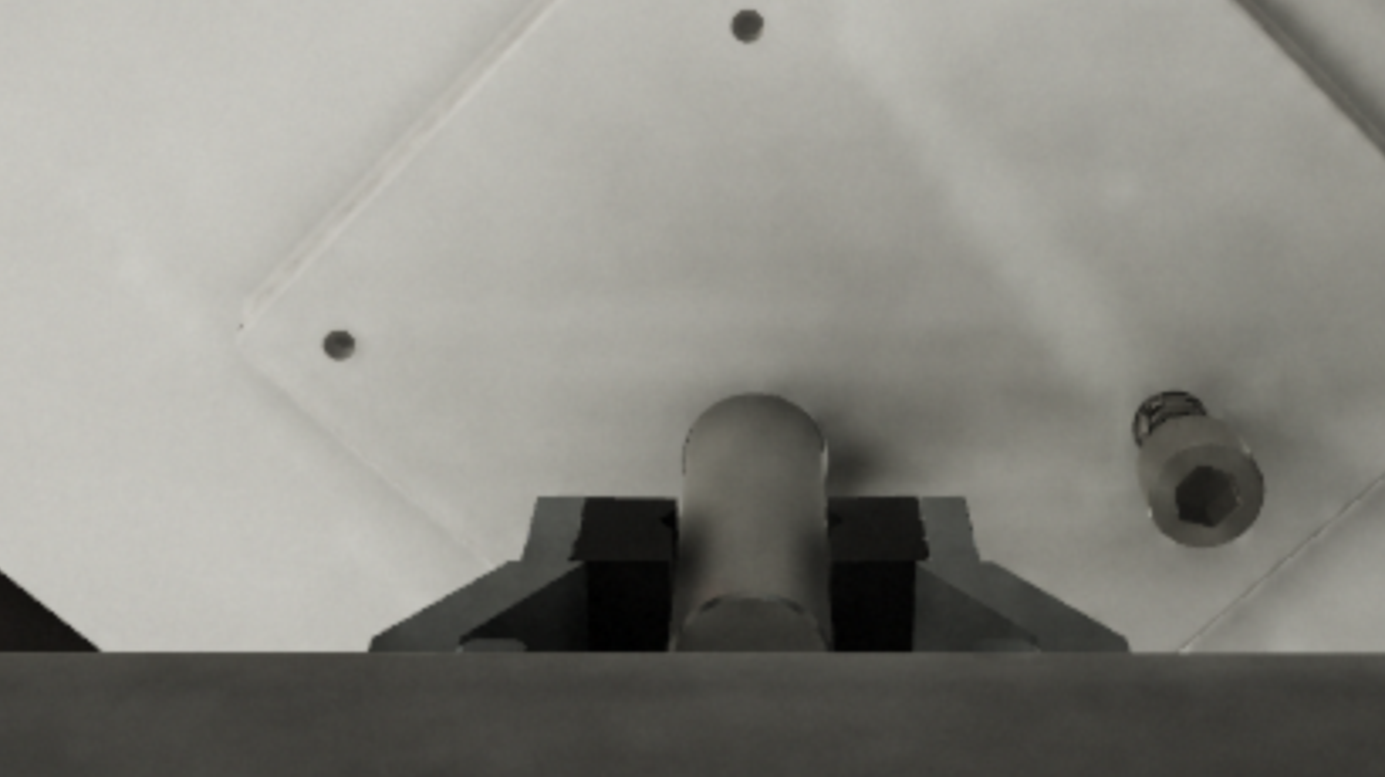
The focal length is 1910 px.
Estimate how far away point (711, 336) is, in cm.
22.3
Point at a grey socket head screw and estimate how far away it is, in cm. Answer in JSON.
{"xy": [1200, 454], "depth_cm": 20.7}
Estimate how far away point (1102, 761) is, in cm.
13.6
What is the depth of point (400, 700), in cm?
14.3
